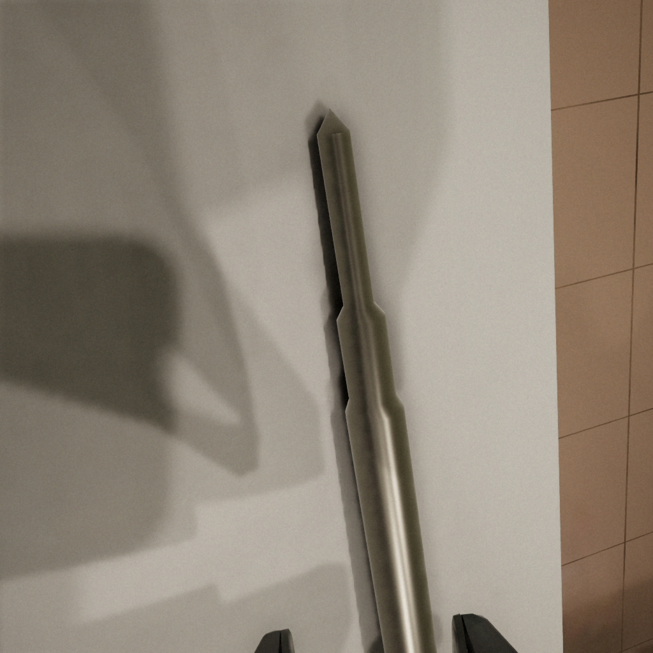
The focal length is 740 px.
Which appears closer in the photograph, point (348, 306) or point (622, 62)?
point (348, 306)

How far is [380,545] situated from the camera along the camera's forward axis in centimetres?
11.6

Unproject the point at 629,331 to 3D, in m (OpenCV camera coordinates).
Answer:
(0.583, 0.009, 1.426)

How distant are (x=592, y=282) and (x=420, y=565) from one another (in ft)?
4.374

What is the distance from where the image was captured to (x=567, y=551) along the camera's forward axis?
1.562 metres

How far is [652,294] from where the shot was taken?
1.416m

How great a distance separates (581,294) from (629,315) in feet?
0.420

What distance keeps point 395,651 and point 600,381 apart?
55.87 inches

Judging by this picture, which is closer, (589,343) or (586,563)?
(589,343)

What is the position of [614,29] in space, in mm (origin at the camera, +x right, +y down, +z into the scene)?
(470, -485, 1210)

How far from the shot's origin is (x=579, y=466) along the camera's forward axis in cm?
149.5

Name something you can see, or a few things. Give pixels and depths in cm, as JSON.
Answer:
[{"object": "long metal rod", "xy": [396, 569], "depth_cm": 11.6}]

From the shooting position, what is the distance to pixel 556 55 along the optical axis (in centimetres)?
119.1

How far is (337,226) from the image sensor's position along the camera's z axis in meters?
0.101

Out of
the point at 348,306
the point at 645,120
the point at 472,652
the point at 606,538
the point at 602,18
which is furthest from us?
the point at 606,538

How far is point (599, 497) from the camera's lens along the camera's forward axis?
1.543m

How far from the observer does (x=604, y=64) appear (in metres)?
1.224

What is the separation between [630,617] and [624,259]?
34.25 inches
